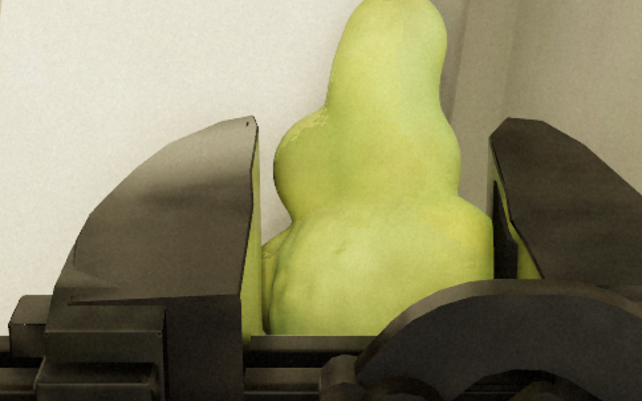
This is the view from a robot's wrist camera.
Question: What's the camera depth reading for the point at [235, 21]? Spell it out.
Answer: twenty centimetres

Question: If I drew a straight line from the point at [235, 21] to the point at [120, 324], how long would it be? Spell it out.
Answer: eight centimetres

Question: Tell me the distance between the camera and the point at [354, 51]. Spell it out.
Answer: seventeen centimetres

Question: Distance from the point at [354, 51] to the point at [377, 140]? Spell it out.
Answer: one centimetre

Question: Estimate the camera's range to the point at [641, 8]. Spell it out.
Answer: twenty-five centimetres

Question: Say the depth of the point at [120, 324]. Spell it out.
Answer: thirteen centimetres

Question: If you measured straight from the point at [641, 8] to the point at [508, 239] with a ruler, what would you get? Spell it out.
Answer: twelve centimetres

